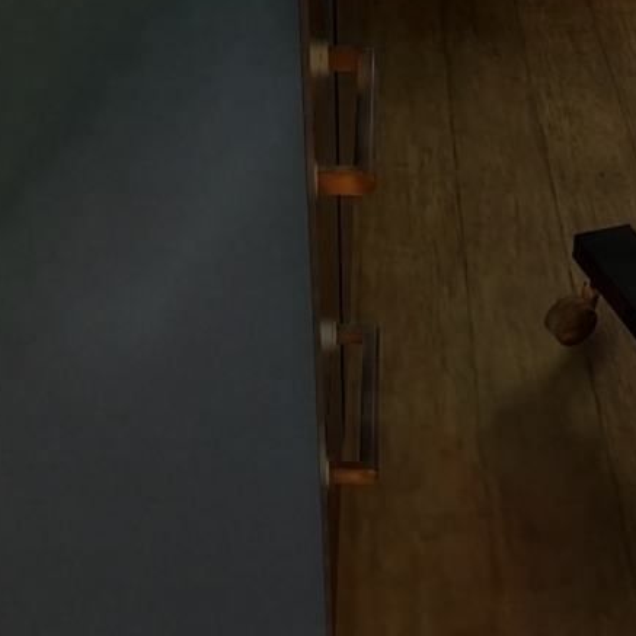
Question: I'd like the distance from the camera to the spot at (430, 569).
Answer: 113.6 cm.

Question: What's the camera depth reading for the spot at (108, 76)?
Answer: 55.8 cm.

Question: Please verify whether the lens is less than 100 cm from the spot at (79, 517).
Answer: Yep.

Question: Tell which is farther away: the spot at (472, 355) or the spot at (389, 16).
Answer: The spot at (389, 16).

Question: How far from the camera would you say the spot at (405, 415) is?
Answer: 132.6 cm.

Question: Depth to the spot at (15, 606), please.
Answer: 76.9 cm.

